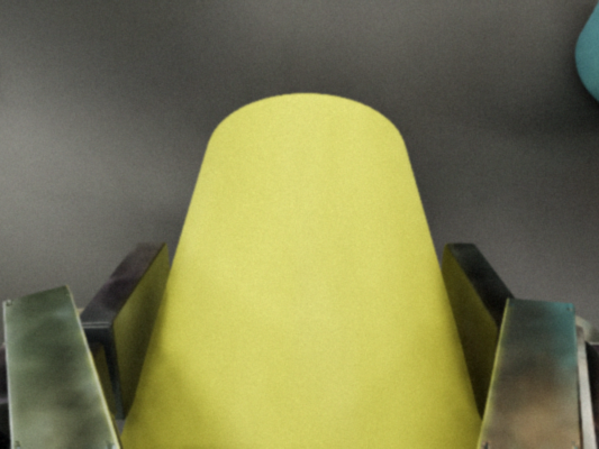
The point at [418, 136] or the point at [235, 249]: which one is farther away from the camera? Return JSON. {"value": "point at [418, 136]"}
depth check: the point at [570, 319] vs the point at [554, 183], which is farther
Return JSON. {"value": "point at [554, 183]"}
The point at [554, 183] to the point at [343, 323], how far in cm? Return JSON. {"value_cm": 16.3}
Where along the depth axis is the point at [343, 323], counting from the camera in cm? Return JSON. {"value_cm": 9.0}
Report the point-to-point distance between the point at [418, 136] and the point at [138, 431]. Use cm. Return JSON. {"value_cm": 16.8}
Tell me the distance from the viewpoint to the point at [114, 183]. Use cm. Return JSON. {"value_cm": 21.4}
